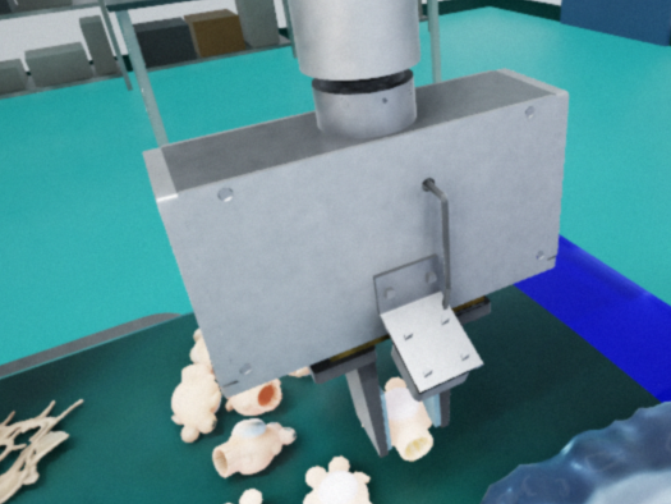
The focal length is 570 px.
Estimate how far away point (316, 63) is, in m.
0.181
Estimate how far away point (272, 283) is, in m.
0.194
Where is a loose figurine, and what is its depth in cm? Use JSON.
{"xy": [205, 397], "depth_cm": 35.2}
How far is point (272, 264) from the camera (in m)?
0.191
